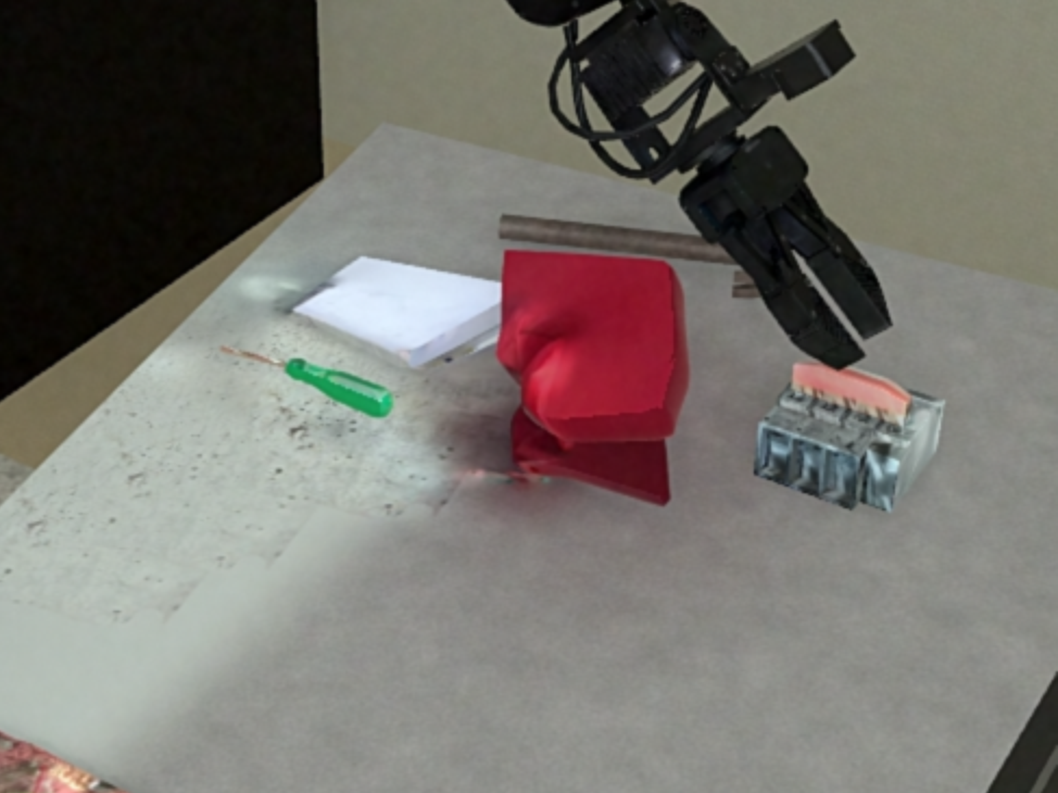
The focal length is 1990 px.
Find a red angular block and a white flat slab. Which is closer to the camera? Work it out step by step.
Red angular block: at (581, 361), depth ≈ 149.7 cm
White flat slab: at (363, 296), depth ≈ 166.7 cm
Comparison: 149.7 < 166.7
Answer: red angular block
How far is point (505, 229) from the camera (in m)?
1.755
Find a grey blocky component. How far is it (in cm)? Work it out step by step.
Pixel: (833, 420)
Edges: (772, 408), (925, 464)
Apparent span = sqrt((925 - 772)^2 + (464 - 408)^2) = 163 px
Actual span ≈ 11.9 cm
Distance = focal length * actual span / apparent span = 1990 * 11.9 / 163 = 145.3 cm
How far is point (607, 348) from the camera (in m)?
1.503
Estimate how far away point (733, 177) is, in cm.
137.1
